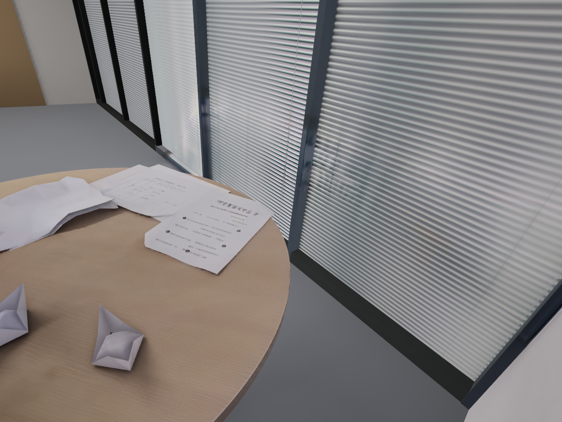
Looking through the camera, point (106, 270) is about 517 millimeters away.
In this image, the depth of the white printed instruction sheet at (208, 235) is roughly 634 millimeters.
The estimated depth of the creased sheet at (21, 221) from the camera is 609 millimeters.
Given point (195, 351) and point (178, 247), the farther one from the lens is point (178, 247).
